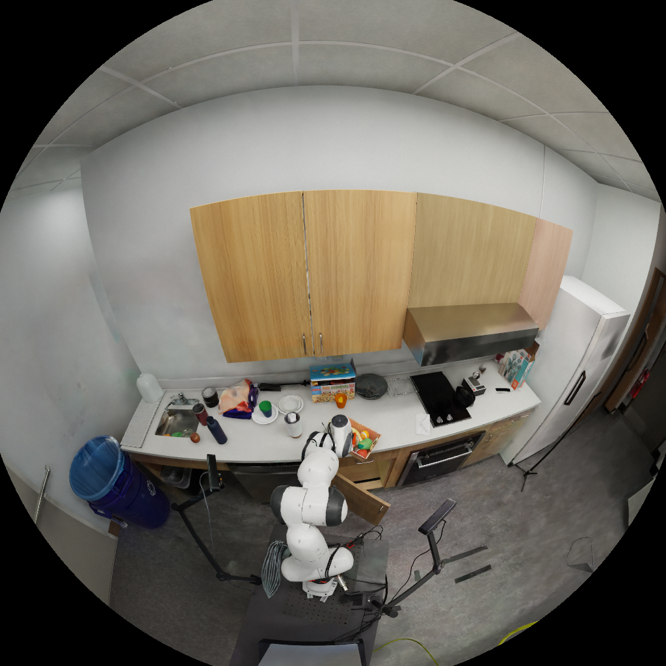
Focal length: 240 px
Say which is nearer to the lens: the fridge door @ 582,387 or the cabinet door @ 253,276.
The cabinet door
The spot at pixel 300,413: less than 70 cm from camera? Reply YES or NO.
NO
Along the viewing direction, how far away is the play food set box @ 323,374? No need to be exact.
152 cm
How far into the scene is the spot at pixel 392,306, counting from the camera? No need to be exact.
110 cm
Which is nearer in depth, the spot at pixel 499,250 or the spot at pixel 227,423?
The spot at pixel 499,250
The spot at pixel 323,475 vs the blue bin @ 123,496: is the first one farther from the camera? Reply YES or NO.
NO
